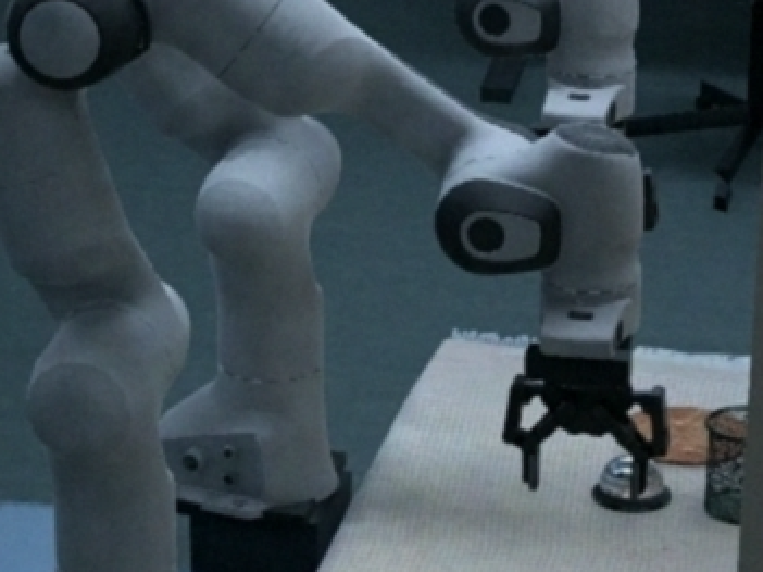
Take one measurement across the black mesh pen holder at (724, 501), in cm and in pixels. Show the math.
Physical size: about 12.7 cm
Edges: (726, 406), (726, 523)
Apparent size = 523 - 406 = 117 px
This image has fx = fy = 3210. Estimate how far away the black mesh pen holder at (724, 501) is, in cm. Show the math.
Depth = focal length * physical size / apparent size = 3210 * 12.7 / 117 = 348.4 cm
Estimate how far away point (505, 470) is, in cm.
351.1
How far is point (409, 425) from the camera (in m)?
3.621
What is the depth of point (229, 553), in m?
3.417
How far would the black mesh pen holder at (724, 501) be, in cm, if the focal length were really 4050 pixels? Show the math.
Depth = focal length * physical size / apparent size = 4050 * 12.7 / 117 = 439.6 cm
